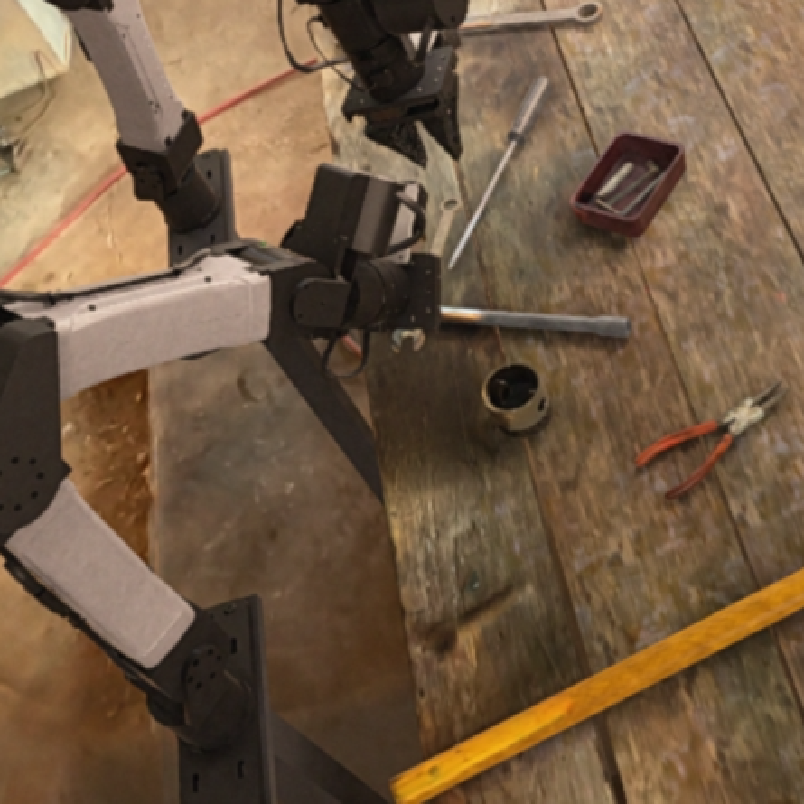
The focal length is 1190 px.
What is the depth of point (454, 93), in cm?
108.9
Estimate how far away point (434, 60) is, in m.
1.066
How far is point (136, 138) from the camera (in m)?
1.234
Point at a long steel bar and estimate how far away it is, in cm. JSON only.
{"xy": [615, 326], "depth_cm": 110.3}
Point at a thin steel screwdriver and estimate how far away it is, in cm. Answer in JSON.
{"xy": [539, 100], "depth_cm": 131.0}
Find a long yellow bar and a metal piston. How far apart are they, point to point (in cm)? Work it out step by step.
Long yellow bar: at (792, 597), depth ≈ 90.0 cm
Metal piston: at (523, 383), depth ≈ 109.9 cm
Offset across the image ≈ 25.5 cm
Depth offset = 109.9 − 90.0 = 19.9 cm
Distance = √(offset across the image² + depth offset²) = √(25.5² + 19.9²) = 32.3 cm
